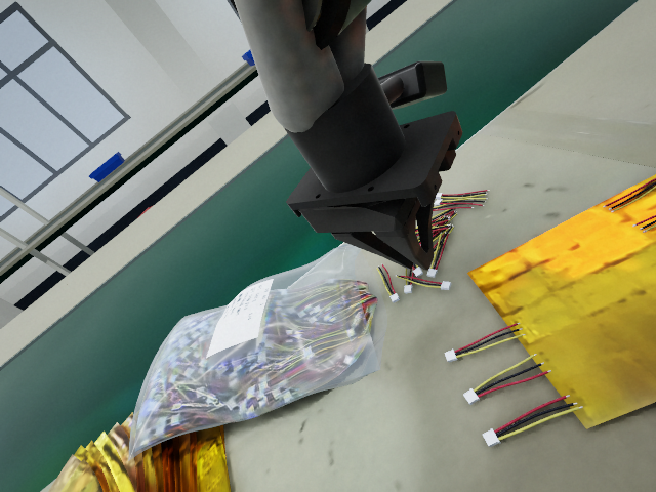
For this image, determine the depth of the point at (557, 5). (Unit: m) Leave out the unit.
0.495
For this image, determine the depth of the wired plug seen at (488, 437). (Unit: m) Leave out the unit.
0.175
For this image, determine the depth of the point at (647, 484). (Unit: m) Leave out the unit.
0.138
